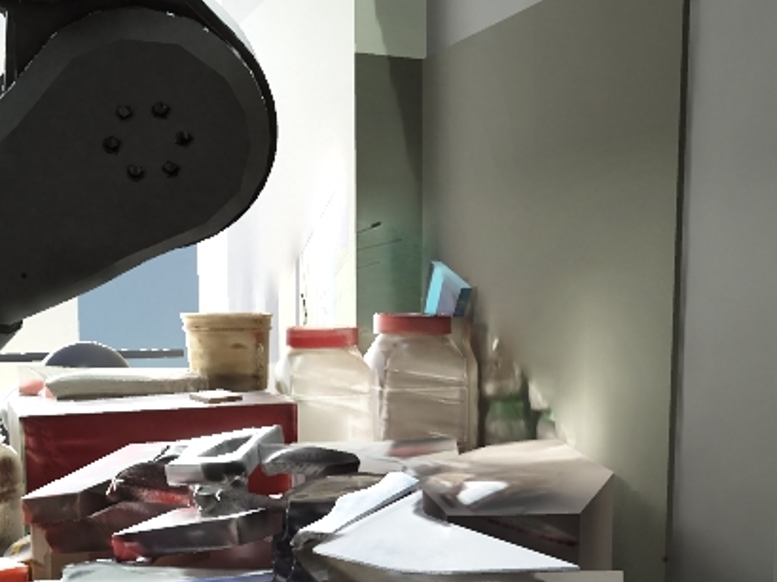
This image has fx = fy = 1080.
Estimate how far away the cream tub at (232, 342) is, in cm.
145.8
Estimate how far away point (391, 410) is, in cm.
149.4
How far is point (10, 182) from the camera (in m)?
0.47
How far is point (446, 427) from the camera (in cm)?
152.2
